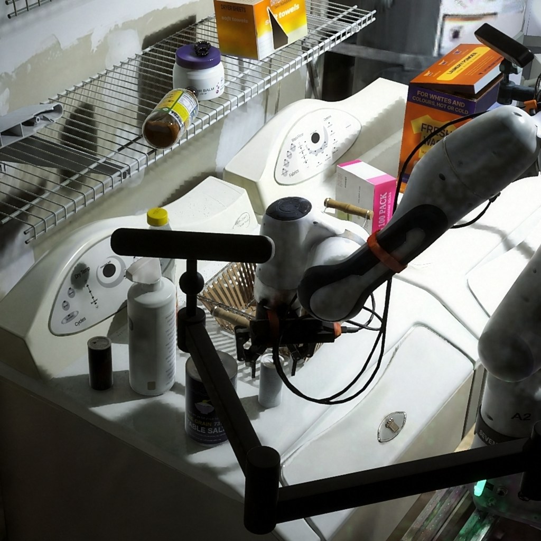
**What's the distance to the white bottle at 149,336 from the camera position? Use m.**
Approx. 1.90 metres.

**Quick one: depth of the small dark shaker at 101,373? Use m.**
Approx. 1.96 metres.

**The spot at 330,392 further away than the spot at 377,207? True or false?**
False.

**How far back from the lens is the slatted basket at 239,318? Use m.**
Approx. 1.95 metres.

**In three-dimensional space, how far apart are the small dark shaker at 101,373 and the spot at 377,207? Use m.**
Approx. 0.73 metres.

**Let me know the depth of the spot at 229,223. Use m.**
Approx. 2.38 metres.

